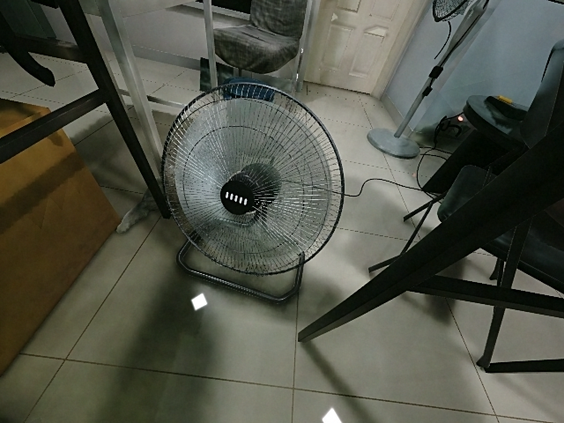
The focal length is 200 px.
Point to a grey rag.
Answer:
[134, 217]

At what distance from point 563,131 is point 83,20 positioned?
2.285 feet

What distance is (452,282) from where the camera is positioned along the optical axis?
0.254 metres

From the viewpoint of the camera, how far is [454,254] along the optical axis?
0.611ft

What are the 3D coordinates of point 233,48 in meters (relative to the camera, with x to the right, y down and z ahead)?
(-0.277, -0.927, 1.152)

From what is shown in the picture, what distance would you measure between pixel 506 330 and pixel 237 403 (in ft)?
3.229

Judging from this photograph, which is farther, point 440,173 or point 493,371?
point 440,173

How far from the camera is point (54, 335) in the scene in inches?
21.42

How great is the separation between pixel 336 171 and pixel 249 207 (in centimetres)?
90.2

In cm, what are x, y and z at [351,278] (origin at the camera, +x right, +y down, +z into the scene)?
(27.1, 26.4, 79.6)

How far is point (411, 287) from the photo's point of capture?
0.244 meters

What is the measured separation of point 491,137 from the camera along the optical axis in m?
0.949

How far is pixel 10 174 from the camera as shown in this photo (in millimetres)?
433

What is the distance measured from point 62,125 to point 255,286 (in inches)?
24.83

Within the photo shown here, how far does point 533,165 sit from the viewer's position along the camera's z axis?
5.13 inches

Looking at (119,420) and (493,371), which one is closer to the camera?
(119,420)

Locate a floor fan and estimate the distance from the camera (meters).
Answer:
[238,137], 0.486 meters

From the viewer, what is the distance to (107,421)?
1.518ft

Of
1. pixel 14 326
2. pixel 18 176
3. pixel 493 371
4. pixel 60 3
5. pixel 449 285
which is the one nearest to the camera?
pixel 449 285
